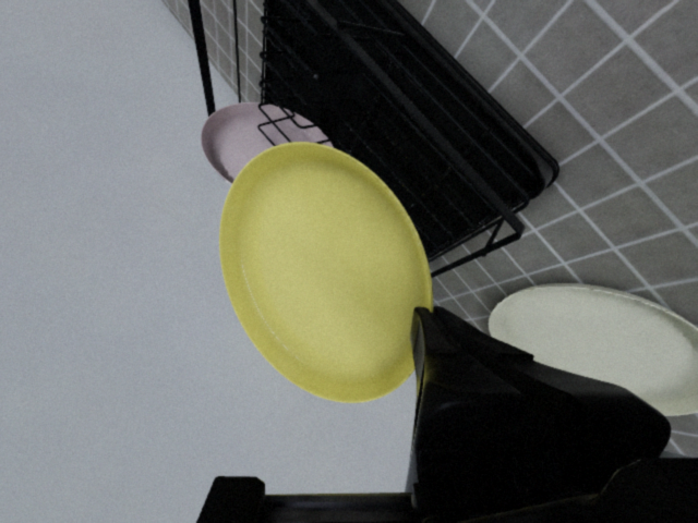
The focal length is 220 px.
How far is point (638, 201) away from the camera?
18.2 cm

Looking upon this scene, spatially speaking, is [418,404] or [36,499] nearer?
[418,404]

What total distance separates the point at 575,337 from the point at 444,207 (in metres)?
0.225

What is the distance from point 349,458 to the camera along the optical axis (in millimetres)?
330

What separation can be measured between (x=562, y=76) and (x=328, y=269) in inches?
9.56

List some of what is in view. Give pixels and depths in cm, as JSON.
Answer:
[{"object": "black dish rack", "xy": [359, 53], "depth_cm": 15.0}, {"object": "yellow plate", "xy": [328, 315], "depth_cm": 17.0}]

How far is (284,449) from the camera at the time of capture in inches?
11.87

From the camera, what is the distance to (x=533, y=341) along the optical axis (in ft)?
1.005

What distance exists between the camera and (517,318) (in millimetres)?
305

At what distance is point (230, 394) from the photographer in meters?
0.299

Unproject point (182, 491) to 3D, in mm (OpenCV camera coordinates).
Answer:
(-192, 266, 250)

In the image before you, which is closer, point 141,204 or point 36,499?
point 36,499

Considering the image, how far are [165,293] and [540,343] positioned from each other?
532 millimetres

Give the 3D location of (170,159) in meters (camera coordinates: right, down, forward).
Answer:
(-0.311, -0.178, 0.378)

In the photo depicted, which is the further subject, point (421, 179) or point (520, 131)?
point (421, 179)

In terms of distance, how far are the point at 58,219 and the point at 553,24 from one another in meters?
0.571

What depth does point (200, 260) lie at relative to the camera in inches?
13.44

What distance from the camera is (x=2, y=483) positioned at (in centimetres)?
20.6
